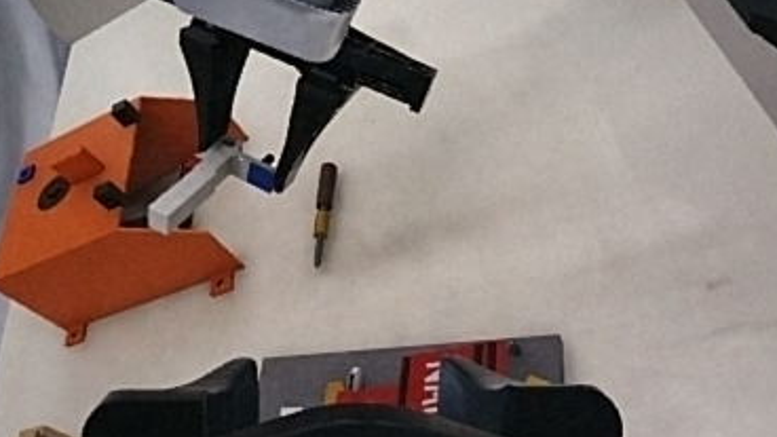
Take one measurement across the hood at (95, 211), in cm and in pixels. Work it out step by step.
True span ~ 18.8 cm
Edges: (68, 131), (129, 308)
Span in the image = sqrt((129 - 68)**2 + (308 - 131)**2) = 187 px
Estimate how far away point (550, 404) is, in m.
0.12
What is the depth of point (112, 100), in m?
0.84
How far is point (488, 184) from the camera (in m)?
0.49
